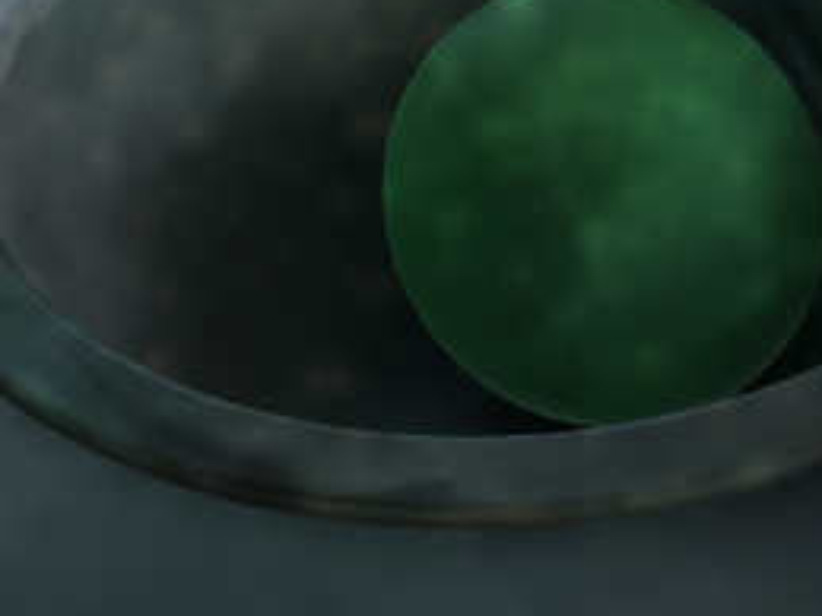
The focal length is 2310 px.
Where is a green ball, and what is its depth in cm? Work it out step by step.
Location: (652, 185)
Endpoints: (391, 245), (821, 150)
Apparent size = √((821 − 391)² + (245 − 150)²) = 440 px
True size ≈ 6.1 cm
Distance = focal length × true size ÷ apparent size = 2310 × 6.1 ÷ 440 = 32.0 cm
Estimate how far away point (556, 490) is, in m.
0.244
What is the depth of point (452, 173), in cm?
31.2
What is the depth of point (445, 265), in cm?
31.4
